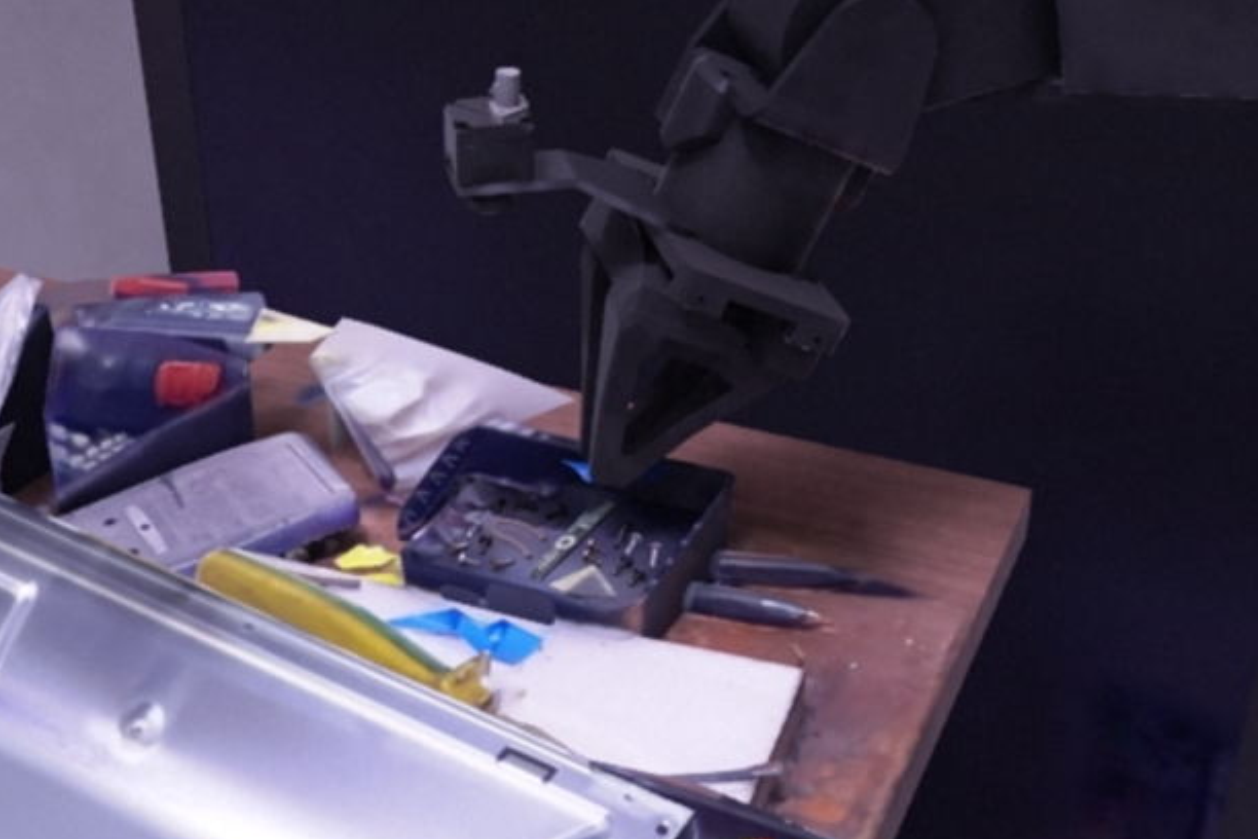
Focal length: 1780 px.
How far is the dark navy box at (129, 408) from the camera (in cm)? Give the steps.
True span ≈ 7.9 cm
Edge pixels: (45, 423), (250, 388)
Apparent span = √((250 − 45)² + (423 − 388)²) = 208 px
Depth = focal length × true span ÷ apparent span = 1780 × 7.9 ÷ 208 = 67.6 cm
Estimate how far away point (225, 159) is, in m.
0.906
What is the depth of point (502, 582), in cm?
62.0
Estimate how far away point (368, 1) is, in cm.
82.7
